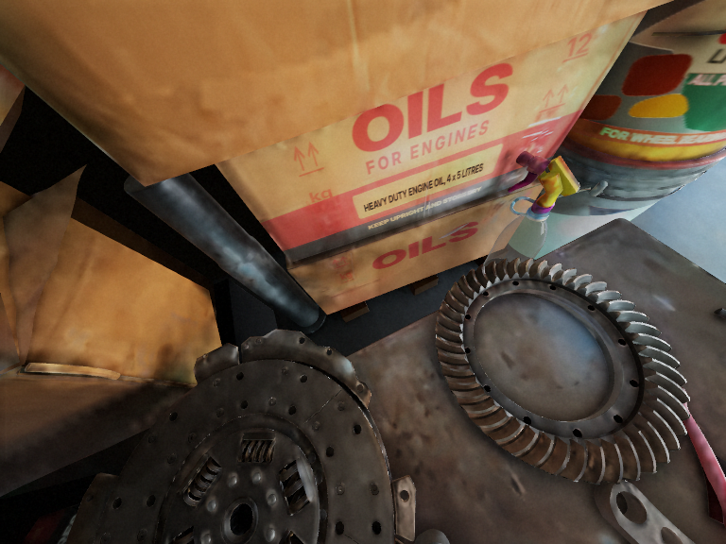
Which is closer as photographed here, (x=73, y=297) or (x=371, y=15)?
(x=371, y=15)

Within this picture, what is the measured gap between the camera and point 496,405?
0.27 metres

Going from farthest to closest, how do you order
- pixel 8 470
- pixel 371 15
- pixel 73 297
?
pixel 8 470
pixel 73 297
pixel 371 15

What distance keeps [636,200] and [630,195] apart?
0.02 m

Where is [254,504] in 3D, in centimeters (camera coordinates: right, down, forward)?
(-11.1, 23.8, 23.2)

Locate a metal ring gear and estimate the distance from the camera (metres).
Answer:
[641, 411], 0.255 metres

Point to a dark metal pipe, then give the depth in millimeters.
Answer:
(205, 231), 366 millimeters

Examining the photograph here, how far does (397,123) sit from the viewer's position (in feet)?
1.08

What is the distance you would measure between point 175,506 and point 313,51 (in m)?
0.47

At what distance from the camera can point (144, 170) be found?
241 mm

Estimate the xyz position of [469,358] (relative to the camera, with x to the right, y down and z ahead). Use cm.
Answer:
(14.9, 12.1, 31.7)

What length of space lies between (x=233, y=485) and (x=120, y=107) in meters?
0.38

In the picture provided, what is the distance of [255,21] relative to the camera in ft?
0.61

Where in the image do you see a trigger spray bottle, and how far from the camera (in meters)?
(527,231), 0.478 meters

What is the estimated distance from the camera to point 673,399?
0.830 ft

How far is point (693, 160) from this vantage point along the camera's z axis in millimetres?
406

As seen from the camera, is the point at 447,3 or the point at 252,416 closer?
the point at 447,3

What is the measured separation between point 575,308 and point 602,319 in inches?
1.20

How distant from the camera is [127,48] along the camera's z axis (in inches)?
6.89

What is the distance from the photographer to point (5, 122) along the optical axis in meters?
0.26
